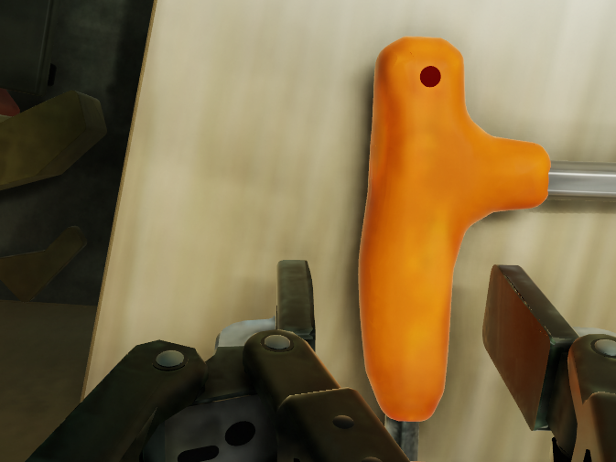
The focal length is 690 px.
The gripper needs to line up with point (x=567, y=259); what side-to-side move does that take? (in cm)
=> From here, 5cm to the right.
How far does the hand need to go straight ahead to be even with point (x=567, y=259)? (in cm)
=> Approx. 2cm.
